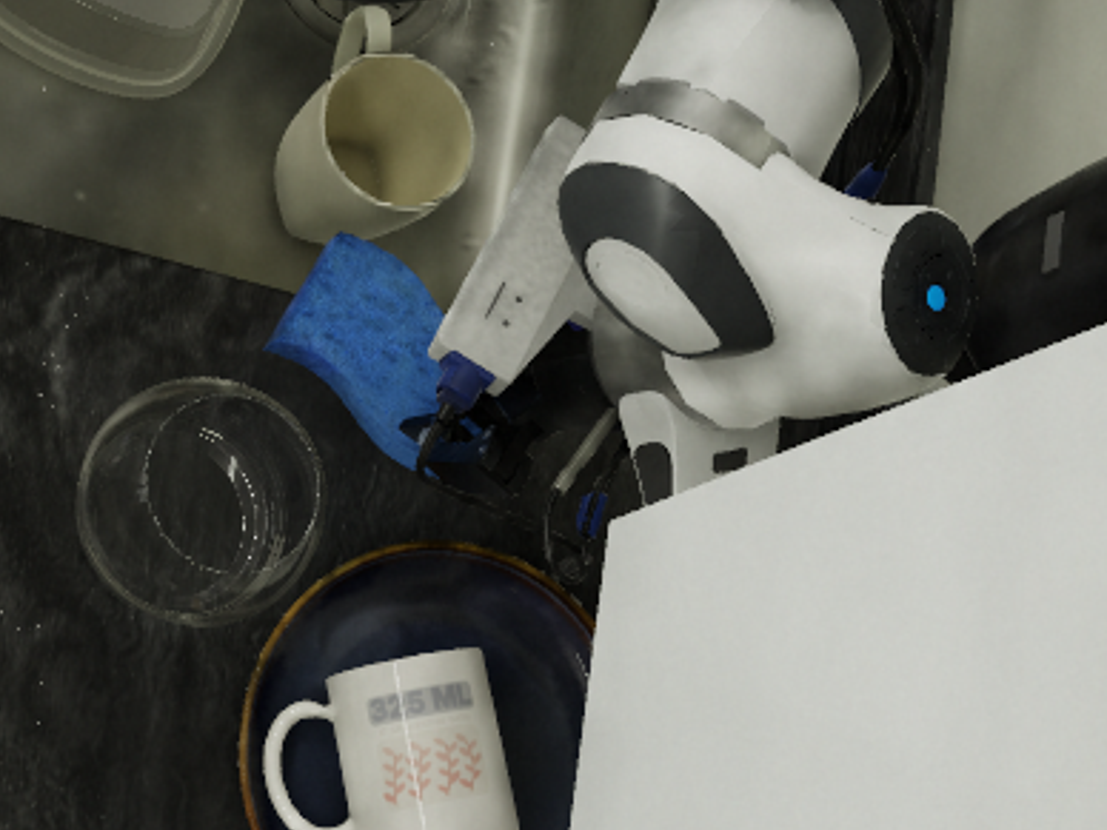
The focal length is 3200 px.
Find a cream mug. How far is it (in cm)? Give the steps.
Pixel: (409, 149)
Edge pixels: (305, 105), (462, 188)
Span in the image = sqrt((462 - 305)^2 + (188 - 105)^2) = 178 px
Real span ≈ 9.8 cm
Depth = focal length * real span / span in the image = 3200 * 9.8 / 178 = 176.2 cm
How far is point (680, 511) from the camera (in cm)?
115.0
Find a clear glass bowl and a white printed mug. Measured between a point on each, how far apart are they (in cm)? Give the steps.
Clear glass bowl: at (198, 526), depth ≈ 162.5 cm
White printed mug: at (400, 740), depth ≈ 156.3 cm
Difference in the image plane ≈ 14.7 cm
Depth difference = 162.5 - 156.3 = 6.2 cm
Distance = sqrt(difference in the image plane^2 + depth difference^2) = sqrt(14.7^2 + 6.2^2) = 16.0 cm
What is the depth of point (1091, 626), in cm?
88.5
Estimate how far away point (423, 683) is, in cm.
156.6
